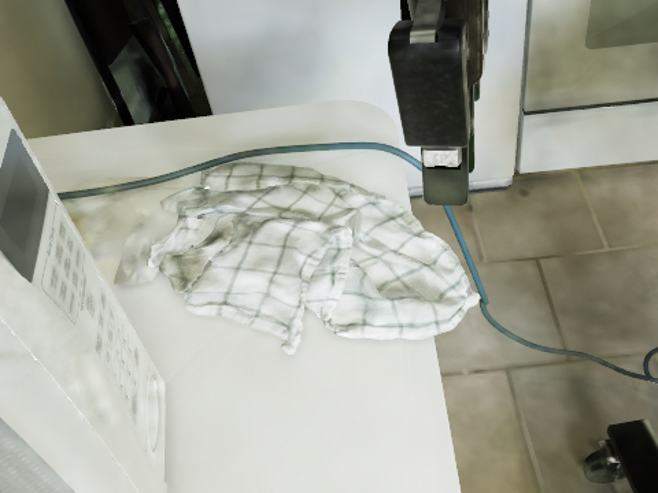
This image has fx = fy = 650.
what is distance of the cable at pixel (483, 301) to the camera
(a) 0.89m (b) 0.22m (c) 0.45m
(a)
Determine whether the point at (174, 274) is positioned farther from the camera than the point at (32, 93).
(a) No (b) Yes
(a)
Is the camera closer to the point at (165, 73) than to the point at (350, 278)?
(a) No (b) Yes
(a)
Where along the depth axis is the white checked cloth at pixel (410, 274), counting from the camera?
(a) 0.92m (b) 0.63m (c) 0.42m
(b)
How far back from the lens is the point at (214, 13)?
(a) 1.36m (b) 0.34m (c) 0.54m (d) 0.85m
(a)
